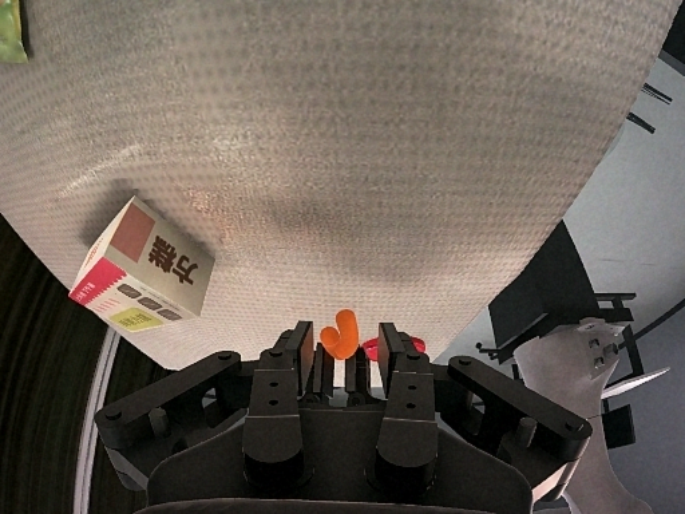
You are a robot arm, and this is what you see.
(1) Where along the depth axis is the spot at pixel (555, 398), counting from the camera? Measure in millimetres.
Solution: 344
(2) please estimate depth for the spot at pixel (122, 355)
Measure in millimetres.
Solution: 733
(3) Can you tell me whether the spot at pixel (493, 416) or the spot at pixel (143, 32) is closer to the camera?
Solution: spot at pixel (493, 416)
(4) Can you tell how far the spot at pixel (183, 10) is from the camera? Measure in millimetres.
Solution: 110
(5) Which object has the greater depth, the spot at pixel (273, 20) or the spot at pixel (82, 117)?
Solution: spot at pixel (82, 117)
